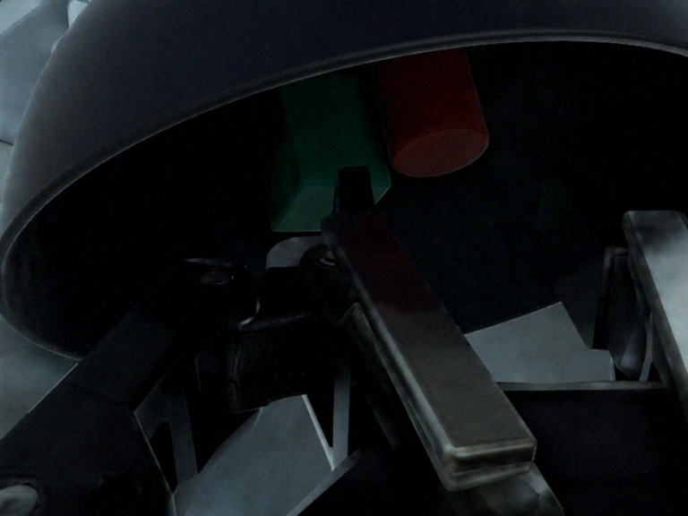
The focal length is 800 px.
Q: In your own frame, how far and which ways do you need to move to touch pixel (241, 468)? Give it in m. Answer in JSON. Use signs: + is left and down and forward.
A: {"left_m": 0.055, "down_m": 0.118, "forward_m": 0.037}
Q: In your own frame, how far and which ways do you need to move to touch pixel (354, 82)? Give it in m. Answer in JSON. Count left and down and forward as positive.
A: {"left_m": 0.018, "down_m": -0.003, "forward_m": 0.062}
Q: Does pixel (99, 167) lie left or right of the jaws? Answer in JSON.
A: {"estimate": "left"}
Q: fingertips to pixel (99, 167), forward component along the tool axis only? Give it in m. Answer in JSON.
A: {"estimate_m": 0.041}
